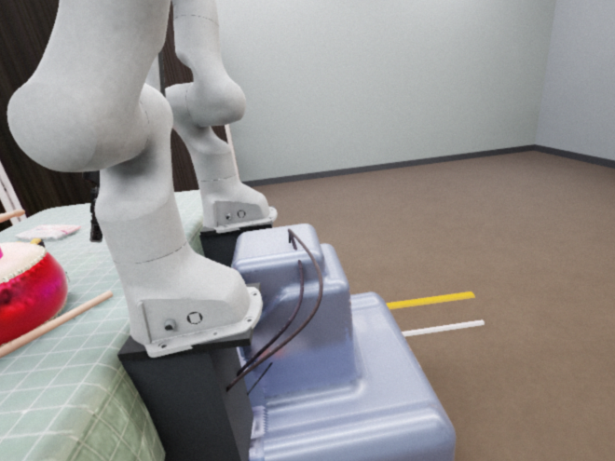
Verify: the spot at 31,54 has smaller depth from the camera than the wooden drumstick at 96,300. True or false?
false
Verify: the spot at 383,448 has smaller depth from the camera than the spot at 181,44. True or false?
true
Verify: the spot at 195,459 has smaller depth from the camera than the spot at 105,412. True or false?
false
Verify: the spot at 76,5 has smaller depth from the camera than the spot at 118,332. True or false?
true
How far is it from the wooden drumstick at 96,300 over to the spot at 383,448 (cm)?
66.5
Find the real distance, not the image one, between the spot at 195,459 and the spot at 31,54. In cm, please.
177.0
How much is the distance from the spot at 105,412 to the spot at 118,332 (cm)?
14.6
